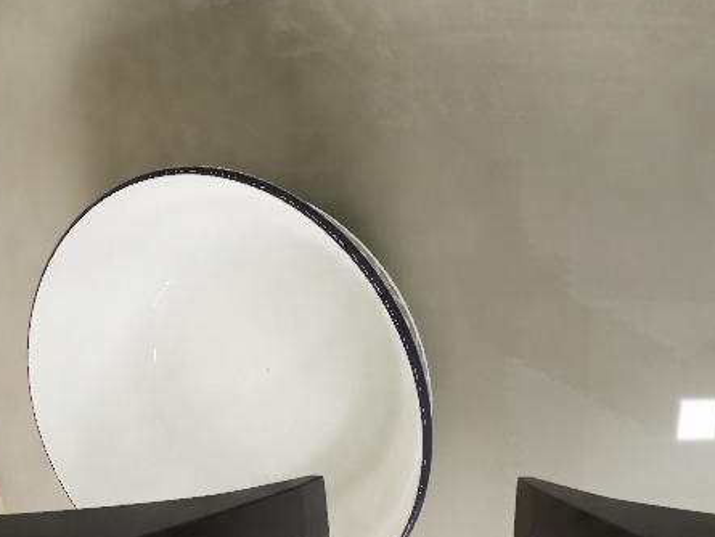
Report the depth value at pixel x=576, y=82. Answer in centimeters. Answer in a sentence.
I'd estimate 18.4 centimeters.

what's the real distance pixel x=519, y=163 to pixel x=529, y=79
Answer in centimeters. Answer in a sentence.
My estimate is 3.3 centimeters.

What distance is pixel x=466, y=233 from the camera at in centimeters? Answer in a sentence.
Pixel x=466, y=233 sits about 19.9 centimeters away.

